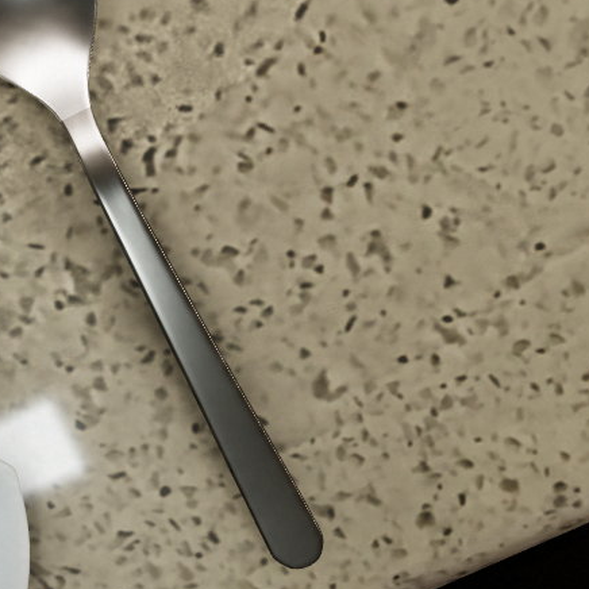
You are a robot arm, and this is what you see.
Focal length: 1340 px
<question>From this vantage point, how far off is the spot at pixel (138, 387)? Reply in plain English.</question>
<answer>Maybe 12.4in.</answer>
<question>What's the depth of the spot at pixel (39, 274) in this frame? Reply in plain English.</question>
<answer>Maybe 12.0in.</answer>
<question>I want to know how far the spot at pixel (223, 322) is from the camera. Reply in plain English.</question>
<answer>12.4in from the camera.</answer>
